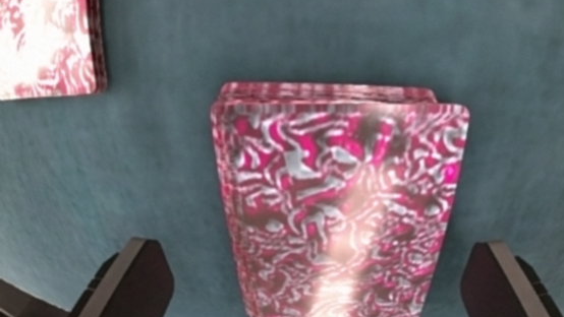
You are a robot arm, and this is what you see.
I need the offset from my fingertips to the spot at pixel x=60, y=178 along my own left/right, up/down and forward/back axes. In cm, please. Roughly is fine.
Left by 10 cm, up by 1 cm and forward by 2 cm
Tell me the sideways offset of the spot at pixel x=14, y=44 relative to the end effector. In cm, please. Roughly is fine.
Left by 10 cm
